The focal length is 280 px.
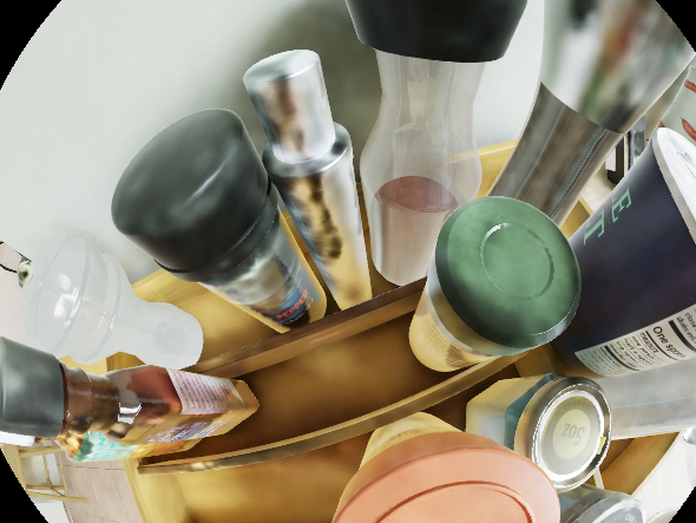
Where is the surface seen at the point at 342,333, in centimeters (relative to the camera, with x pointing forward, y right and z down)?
(15.5, -0.3, 4.1)

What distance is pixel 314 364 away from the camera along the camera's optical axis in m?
0.16

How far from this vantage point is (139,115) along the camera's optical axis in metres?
0.08

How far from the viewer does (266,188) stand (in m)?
0.08

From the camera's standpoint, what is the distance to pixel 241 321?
181 millimetres

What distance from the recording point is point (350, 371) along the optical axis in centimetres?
15.8

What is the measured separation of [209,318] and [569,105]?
0.24m

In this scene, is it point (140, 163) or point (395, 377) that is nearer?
point (140, 163)

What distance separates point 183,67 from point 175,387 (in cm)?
12.8

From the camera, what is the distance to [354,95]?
0.12m

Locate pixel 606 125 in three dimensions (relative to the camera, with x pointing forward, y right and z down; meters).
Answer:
(0.058, 0.091, -0.049)

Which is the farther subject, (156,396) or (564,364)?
(564,364)

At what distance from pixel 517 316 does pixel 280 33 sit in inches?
5.00

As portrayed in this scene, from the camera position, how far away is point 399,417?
111 millimetres

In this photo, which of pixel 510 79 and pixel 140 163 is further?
pixel 510 79

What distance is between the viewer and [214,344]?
0.18 meters

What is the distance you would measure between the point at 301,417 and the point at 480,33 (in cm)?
19.0
